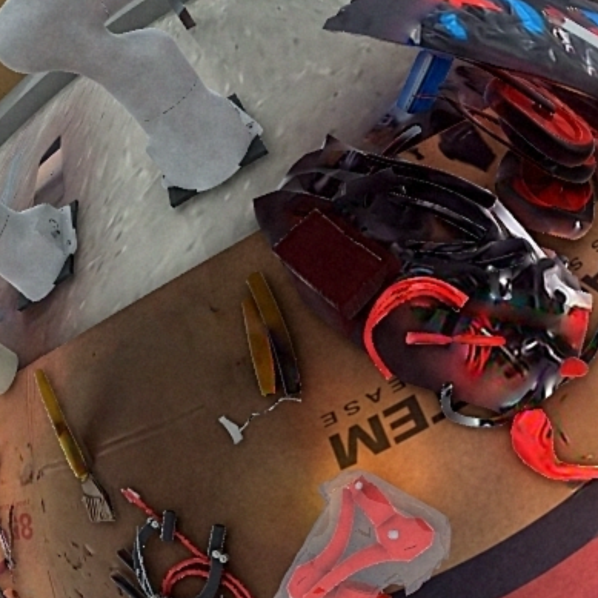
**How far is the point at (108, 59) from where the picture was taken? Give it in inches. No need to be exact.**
around 12 inches

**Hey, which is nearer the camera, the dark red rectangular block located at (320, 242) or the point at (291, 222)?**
the dark red rectangular block located at (320, 242)

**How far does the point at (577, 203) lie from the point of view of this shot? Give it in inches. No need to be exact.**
around 12 inches

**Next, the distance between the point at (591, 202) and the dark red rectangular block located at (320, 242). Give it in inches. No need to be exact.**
around 12 inches

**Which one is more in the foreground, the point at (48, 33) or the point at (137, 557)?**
the point at (48, 33)

